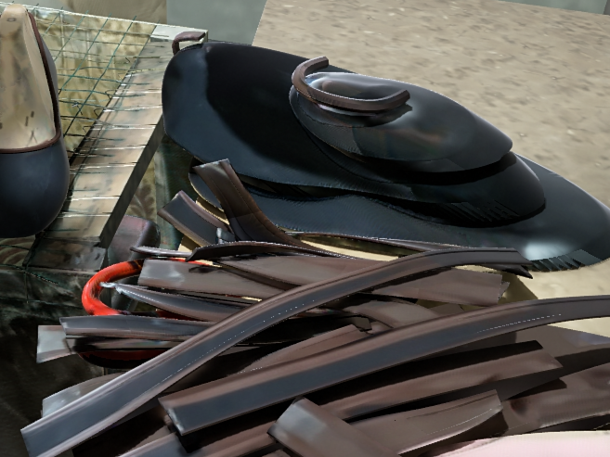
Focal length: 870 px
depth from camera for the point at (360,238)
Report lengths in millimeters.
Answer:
521
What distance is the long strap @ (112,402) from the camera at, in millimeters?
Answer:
391
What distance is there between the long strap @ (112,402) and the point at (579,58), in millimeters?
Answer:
693
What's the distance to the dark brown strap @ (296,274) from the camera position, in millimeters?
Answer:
455
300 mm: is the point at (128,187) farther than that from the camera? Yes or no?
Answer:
yes
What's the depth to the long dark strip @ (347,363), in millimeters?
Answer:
413
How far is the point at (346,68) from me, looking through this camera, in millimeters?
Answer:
816
